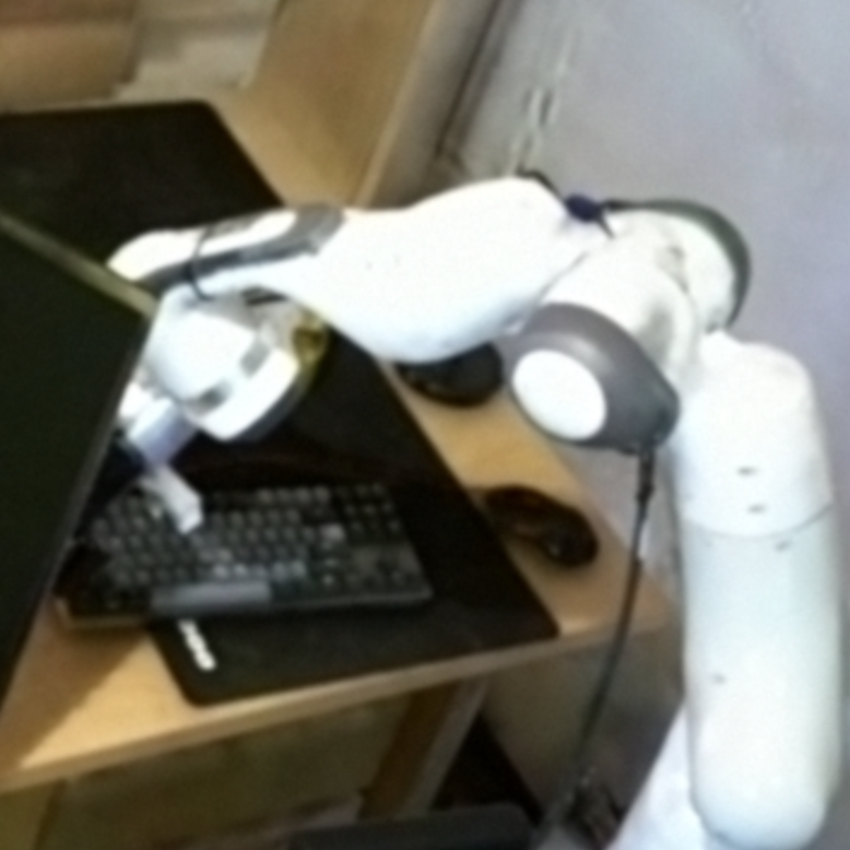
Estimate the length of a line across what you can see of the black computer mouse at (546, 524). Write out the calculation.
True span ≈ 12.0 cm
Edges: (489, 490), (596, 553)
Apparent span = √((596 − 489)² + (553 − 490)²) = 124 px
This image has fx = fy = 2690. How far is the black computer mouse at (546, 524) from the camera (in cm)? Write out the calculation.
Distance from the camera = focal length × true span / apparent span = 2690 × 12.0 / 124 = 260.3 cm
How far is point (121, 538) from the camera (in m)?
2.415
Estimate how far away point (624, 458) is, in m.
3.127
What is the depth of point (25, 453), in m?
1.970
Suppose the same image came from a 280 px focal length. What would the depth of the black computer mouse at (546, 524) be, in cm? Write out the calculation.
Distance from the camera = focal length × true span / apparent span = 280 × 12.0 / 124 = 27.1 cm
